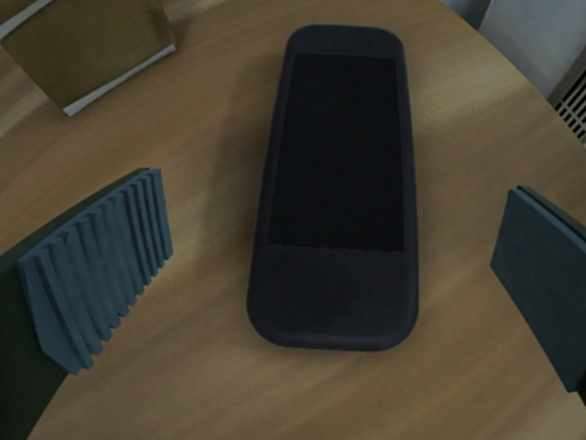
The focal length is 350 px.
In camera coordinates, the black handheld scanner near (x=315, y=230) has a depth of 12.2cm.
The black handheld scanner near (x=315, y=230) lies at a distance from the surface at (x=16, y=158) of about 21.8cm.
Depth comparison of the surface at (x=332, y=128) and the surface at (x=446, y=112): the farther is the surface at (x=446, y=112).
